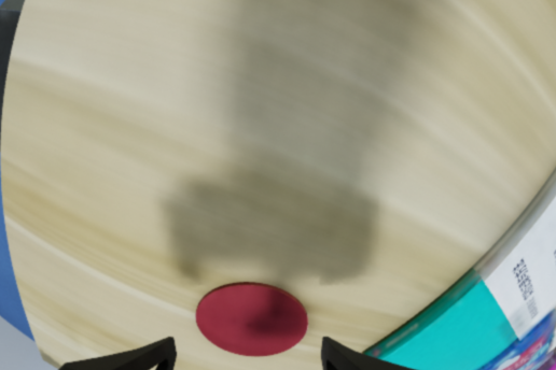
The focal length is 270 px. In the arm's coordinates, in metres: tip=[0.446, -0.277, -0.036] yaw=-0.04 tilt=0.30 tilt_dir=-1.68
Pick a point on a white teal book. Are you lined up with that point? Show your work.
White teal book: pixel (553, 219)
Spot straight below the gripper: (252, 290)
Error right in the picture: about 0.255 m
Error up in the picture: about 0.060 m
Picture right, in the arm's axes = (cos(yaw), sin(yaw)) = (cos(-0.04), sin(-0.04)) = (0.999, -0.040)
Picture up, in the arm's axes = (-sin(yaw), cos(yaw)) = (0.040, 0.999)
Move = error right * picture right + error up * picture up = 0.255 * (0.999, -0.040) + 0.060 * (0.040, 0.999) = (0.257, 0.050) m
Goal = tip + move = (0.446, -0.277) + (0.257, 0.050) = (0.703, -0.227) m
Length of the move = sqrt(0.257^2 + 0.050^2) = 0.262 m
Lined up (within 0.02 m)? 0.262 >= 0.02, so no
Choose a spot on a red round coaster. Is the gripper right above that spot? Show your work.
Red round coaster: pixel (256, 322)
Spot straight below the gripper: (252, 290)
Error right in the picture: about 0.002 m
Error up in the picture: about -0.035 m
Picture right, in the arm's axes = (cos(yaw), sin(yaw)) = (cos(-0.04), sin(-0.04)) = (0.999, -0.040)
Picture up, in the arm's axes = (-sin(yaw), cos(yaw)) = (0.040, 0.999)
Move = error right * picture right + error up * picture up = 0.002 * (0.999, -0.040) + (-0.035) * (0.040, 0.999) = (0.001, -0.035) m
Goal = tip + move = (0.446, -0.277) + (0.001, -0.035) = (0.447, -0.312) m
Length of the move = sqrt(0.001^2 + (-0.035)^2) = 0.035 m
Lined up (within 0.02 m)? 0.035 >= 0.02, so no
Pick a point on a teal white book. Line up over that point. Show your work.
Teal white book: pixel (473, 315)
Spot straight below the gripper: (252, 290)
Error right in the picture: about 0.197 m
Error up in the picture: about -0.037 m
Picture right, in the arm's axes = (cos(yaw), sin(yaw)) = (cos(-0.04), sin(-0.04)) = (0.999, -0.040)
Picture up, in the arm's axes = (-sin(yaw), cos(yaw)) = (0.040, 0.999)
Move = error right * picture right + error up * picture up = 0.197 * (0.999, -0.040) + (-0.037) * (0.040, 0.999) = (0.195, -0.045) m
Goal = tip + move = (0.446, -0.277) + (0.195, -0.045) = (0.641, -0.322) m
Length of the move = sqrt(0.195^2 + (-0.045)^2) = 0.200 m
Lined up before moving (within 0.02 m)? 0.200 >= 0.02, so no
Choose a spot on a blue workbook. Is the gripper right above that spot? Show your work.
Blue workbook: pixel (519, 366)
Spot straight below the gripper: (252, 290)
Error right in the picture: about 0.384 m
Error up in the picture: about -0.184 m
Picture right, in the arm's axes = (cos(yaw), sin(yaw)) = (cos(-0.04), sin(-0.04)) = (0.999, -0.040)
Picture up, in the arm's axes = (-sin(yaw), cos(yaw)) = (0.040, 0.999)
Move = error right * picture right + error up * picture up = 0.384 * (0.999, -0.040) + (-0.184) * (0.040, 0.999) = (0.376, -0.199) m
Goal = tip + move = (0.446, -0.277) + (0.376, -0.199) = (0.822, -0.476) m
Length of the move = sqrt(0.376^2 + (-0.199)^2) = 0.425 m
Lined up (within 0.02 m)? 0.425 >= 0.02, so no
